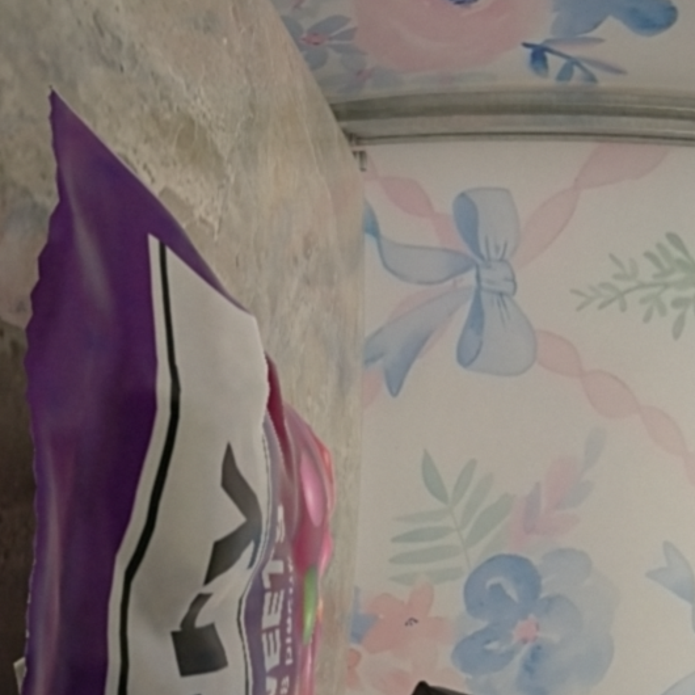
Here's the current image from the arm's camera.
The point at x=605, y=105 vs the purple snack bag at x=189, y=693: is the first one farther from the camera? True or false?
true
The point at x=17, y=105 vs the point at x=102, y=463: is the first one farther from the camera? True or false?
true
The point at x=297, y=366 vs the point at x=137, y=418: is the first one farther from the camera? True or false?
true
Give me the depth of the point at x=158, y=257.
68mm
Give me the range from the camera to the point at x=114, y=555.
58mm
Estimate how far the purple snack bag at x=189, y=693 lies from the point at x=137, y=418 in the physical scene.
32mm
